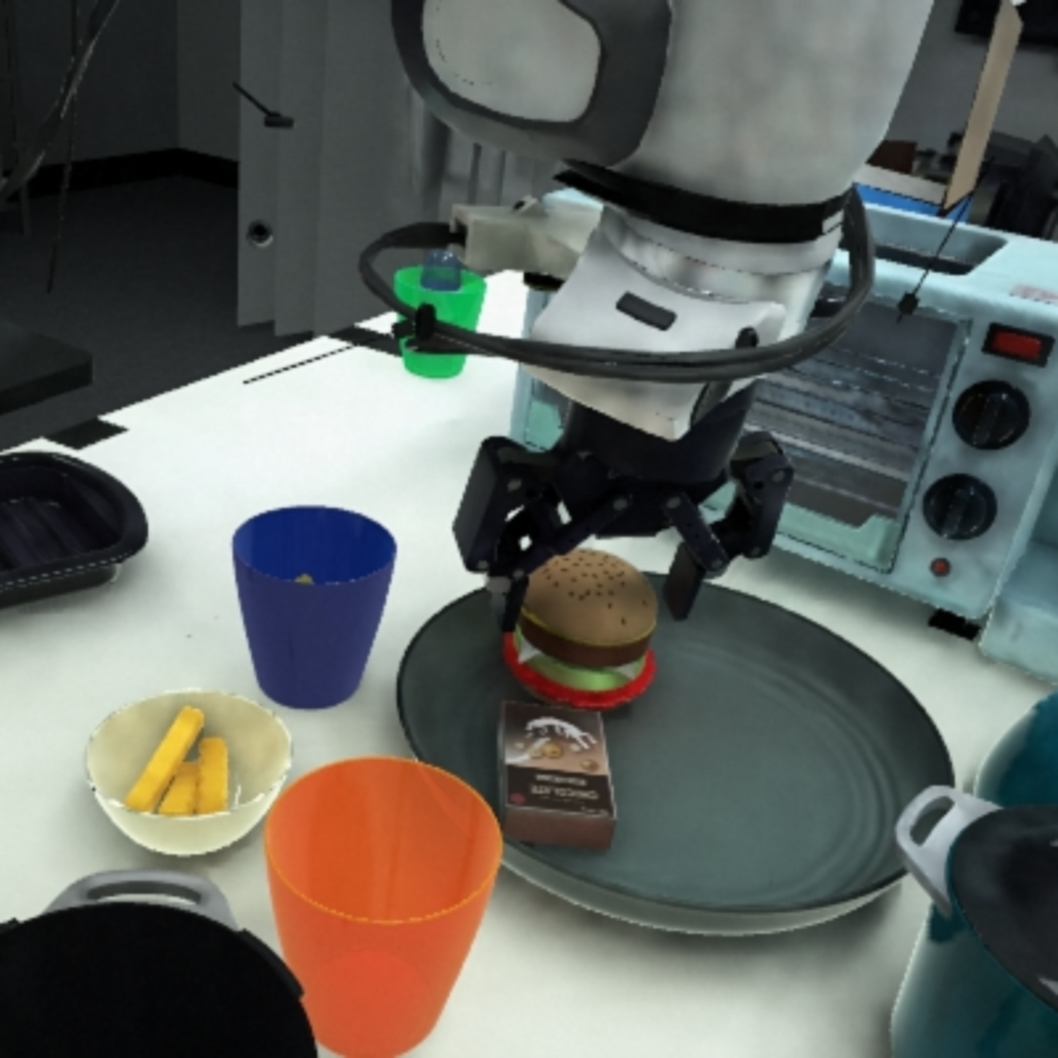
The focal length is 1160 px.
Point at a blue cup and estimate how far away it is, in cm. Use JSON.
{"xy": [292, 620], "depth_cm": 52.5}
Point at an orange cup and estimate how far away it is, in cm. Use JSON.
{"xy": [358, 953], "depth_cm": 35.2}
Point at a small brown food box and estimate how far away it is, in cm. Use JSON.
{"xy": [540, 744], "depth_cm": 51.7}
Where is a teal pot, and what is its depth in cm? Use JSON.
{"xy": [948, 985], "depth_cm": 37.4}
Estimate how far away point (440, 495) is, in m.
0.791
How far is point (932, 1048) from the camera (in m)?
0.383
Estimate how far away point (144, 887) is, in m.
0.343
